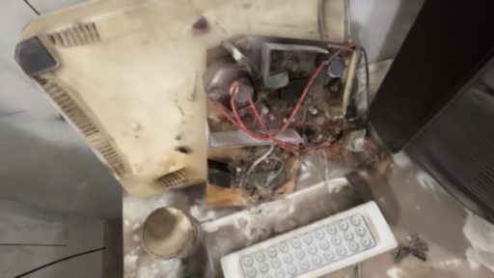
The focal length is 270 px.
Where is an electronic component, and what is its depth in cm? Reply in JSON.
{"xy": [359, 149], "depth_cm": 47.0}
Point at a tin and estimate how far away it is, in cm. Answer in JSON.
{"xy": [162, 235], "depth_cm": 40.6}
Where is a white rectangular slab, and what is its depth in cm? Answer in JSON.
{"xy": [340, 238], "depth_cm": 39.7}
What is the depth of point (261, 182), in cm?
44.9
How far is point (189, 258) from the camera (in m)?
0.462
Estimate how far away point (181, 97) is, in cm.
38.0
